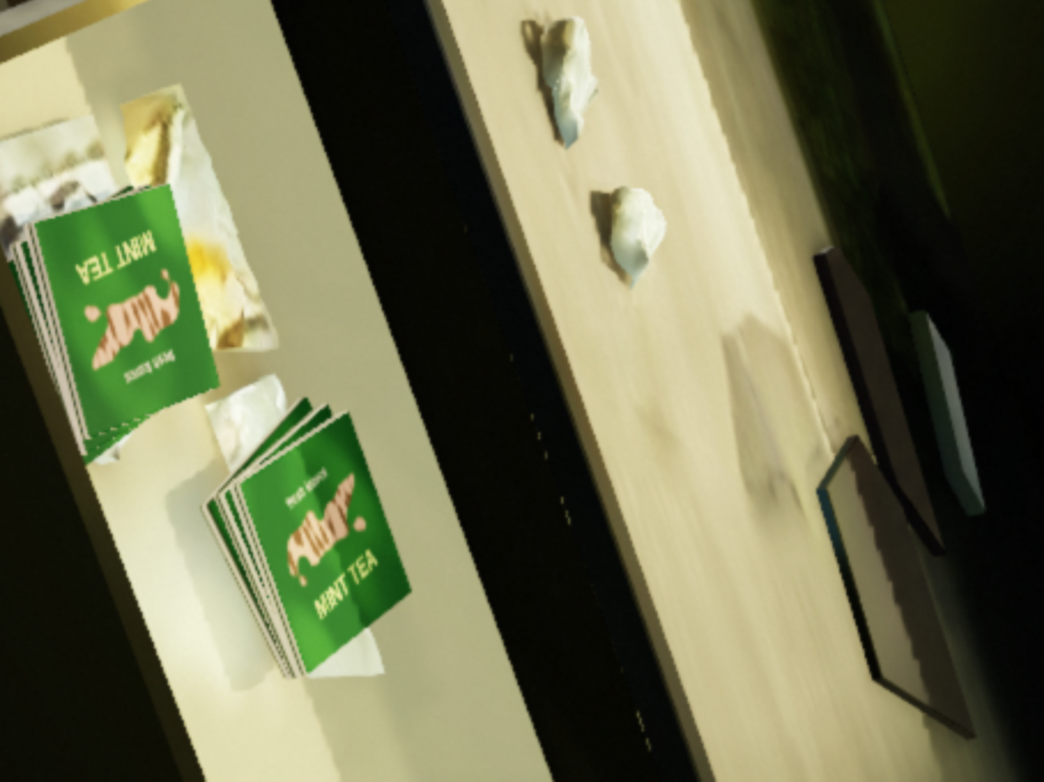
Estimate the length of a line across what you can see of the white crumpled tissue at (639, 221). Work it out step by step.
Actual size ≈ 5.4 cm
Edge pixels: (639, 188), (639, 280)
Size in pixels = 280 - 188 = 92 px
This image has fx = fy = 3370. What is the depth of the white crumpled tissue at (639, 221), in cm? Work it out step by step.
Depth = focal length × actual size / size in pixels = 3370 × 5.4 / 92 = 197.8 cm
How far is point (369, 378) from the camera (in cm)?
203.7
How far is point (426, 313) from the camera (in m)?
2.056
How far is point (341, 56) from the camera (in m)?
2.024
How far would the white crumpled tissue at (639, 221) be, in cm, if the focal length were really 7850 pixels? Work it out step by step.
Depth = focal length × actual size / size in pixels = 7850 × 5.4 / 92 = 460.8 cm
